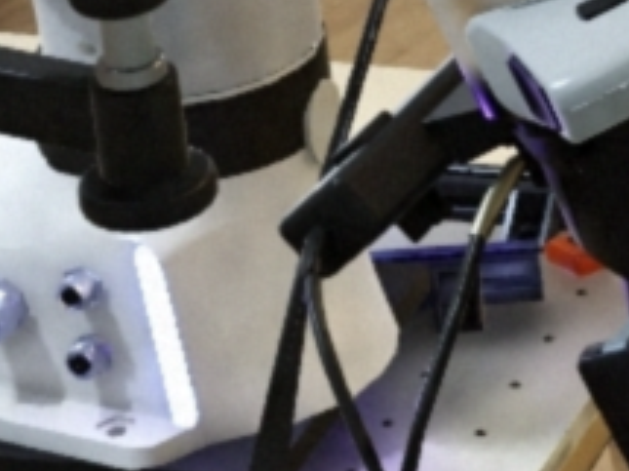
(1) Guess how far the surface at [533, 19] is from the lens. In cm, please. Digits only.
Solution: 133
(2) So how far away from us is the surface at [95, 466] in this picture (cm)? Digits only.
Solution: 173
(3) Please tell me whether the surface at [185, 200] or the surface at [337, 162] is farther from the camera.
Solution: surface at [337, 162]
